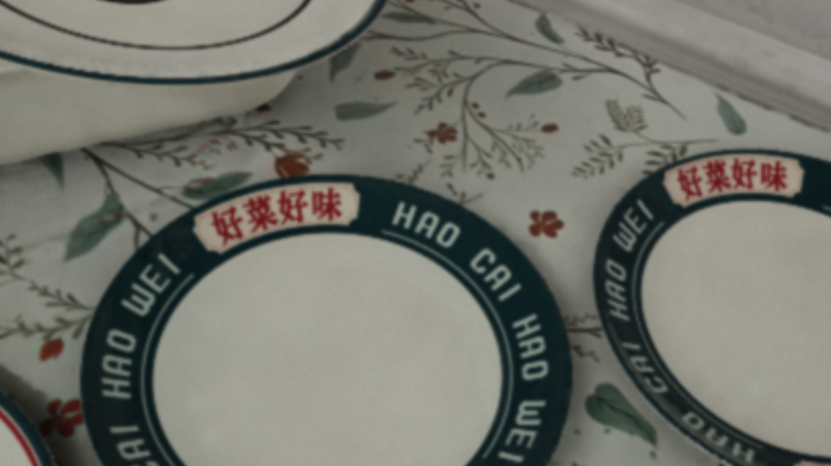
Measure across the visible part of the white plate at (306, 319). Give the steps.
Actual span: about 17.8 cm
Edges: (80, 378), (572, 378)
Span in pixels = 572 - 80 = 492 px
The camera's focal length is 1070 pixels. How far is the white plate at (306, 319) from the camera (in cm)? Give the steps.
Distance = focal length * actual span / span in pixels = 1070 * 17.8 / 492 = 38.7 cm
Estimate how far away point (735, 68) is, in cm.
58.7
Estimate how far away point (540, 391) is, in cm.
40.1
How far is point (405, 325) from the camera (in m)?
0.42
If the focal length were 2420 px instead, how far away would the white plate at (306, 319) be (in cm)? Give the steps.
Distance = focal length * actual span / span in pixels = 2420 * 17.8 / 492 = 87.6 cm
